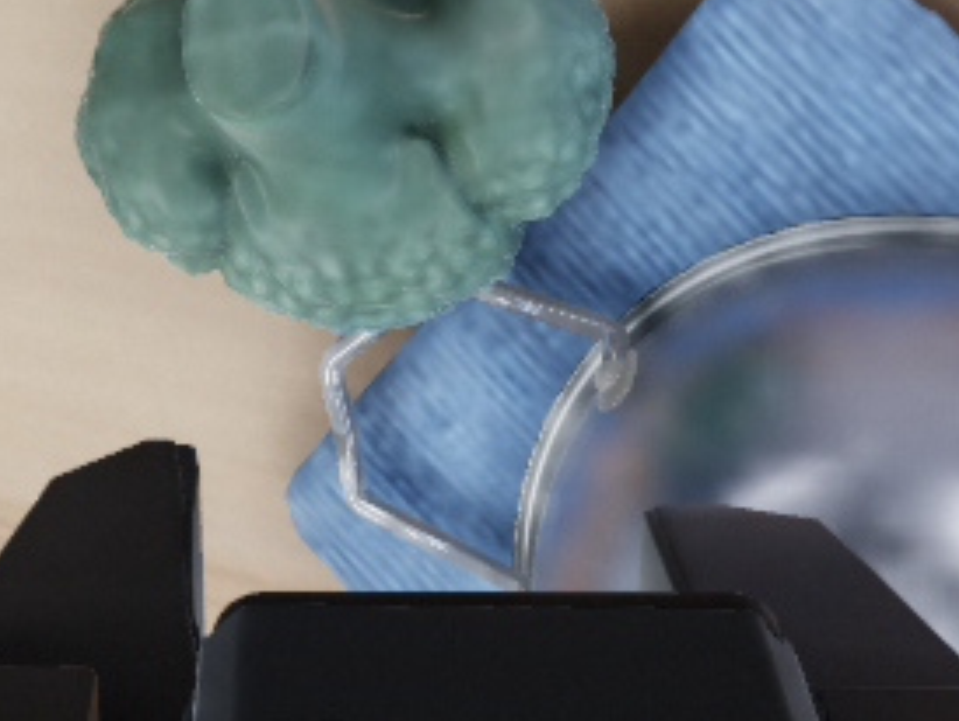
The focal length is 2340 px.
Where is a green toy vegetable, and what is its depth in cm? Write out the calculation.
Pixel: (365, 92)
Opposite edges: (119, 6), (580, 179)
Span in the image = √((580 − 119)² + (179 − 6)²) = 492 px
Actual span ≈ 5.2 cm
Depth = focal length × actual span ÷ span in the image = 2340 × 5.2 ÷ 492 = 24.7 cm
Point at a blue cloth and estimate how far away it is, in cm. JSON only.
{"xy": [873, 96], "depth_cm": 23.5}
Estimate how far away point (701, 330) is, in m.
0.243
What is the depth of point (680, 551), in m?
0.170
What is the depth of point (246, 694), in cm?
10.5
